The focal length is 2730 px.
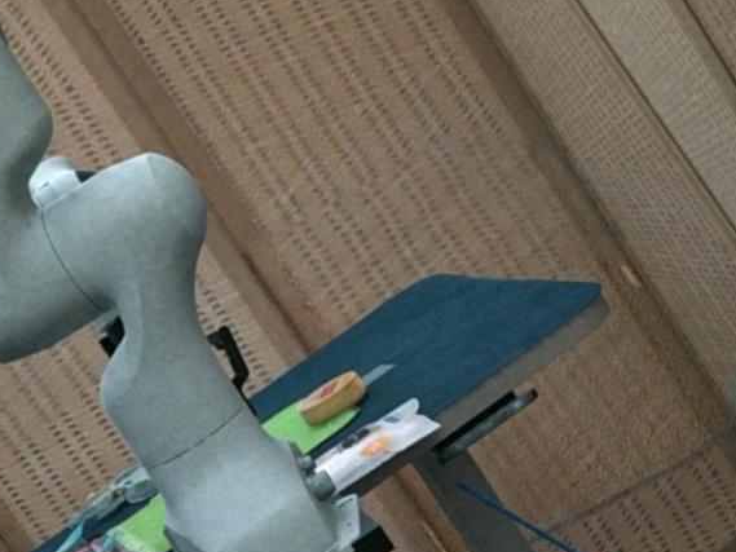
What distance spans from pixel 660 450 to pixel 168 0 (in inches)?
38.46

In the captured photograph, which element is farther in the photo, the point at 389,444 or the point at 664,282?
the point at 664,282

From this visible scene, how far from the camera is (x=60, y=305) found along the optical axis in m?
2.415

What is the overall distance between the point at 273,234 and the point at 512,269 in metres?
0.368

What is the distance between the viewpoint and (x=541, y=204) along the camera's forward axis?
3.958 meters

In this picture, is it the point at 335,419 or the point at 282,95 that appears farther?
the point at 282,95

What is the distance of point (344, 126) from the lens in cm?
385.3

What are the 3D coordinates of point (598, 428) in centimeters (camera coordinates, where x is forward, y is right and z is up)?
(396.8, 33.4, -22.2)

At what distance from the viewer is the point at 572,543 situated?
3.938m

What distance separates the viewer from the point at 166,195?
7.859ft

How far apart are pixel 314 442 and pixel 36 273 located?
24.13 inches

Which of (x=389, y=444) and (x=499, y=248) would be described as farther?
(x=499, y=248)

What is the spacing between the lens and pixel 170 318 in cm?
242.1

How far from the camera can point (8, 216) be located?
239.9cm

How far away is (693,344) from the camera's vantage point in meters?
3.991

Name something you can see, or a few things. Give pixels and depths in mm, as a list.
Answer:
- round tan cylinder (324, 402): 2981 mm

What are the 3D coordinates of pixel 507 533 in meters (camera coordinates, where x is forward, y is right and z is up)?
(3.097, 0.159, -0.292)

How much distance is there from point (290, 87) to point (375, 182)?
0.600 feet
